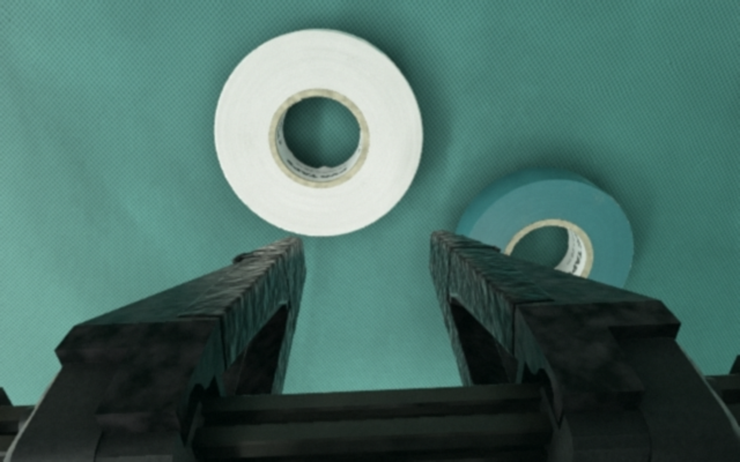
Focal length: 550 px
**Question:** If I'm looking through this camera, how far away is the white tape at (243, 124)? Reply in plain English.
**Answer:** Seen from the camera, the white tape at (243, 124) lies at a depth of 19.9 centimetres.

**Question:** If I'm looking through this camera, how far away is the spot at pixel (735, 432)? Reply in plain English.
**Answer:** Seen from the camera, the spot at pixel (735, 432) lies at a depth of 7.6 centimetres.

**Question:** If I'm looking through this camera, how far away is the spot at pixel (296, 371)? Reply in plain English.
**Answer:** Seen from the camera, the spot at pixel (296, 371) lies at a depth of 26.3 centimetres.

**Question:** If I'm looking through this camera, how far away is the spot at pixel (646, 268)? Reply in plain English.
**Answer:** Seen from the camera, the spot at pixel (646, 268) lies at a depth of 24.8 centimetres.

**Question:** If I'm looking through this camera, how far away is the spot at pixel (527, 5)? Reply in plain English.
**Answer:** Seen from the camera, the spot at pixel (527, 5) lies at a depth of 20.6 centimetres.

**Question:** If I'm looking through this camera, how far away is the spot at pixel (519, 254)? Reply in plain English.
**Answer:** Seen from the camera, the spot at pixel (519, 254) lies at a depth of 24.4 centimetres.

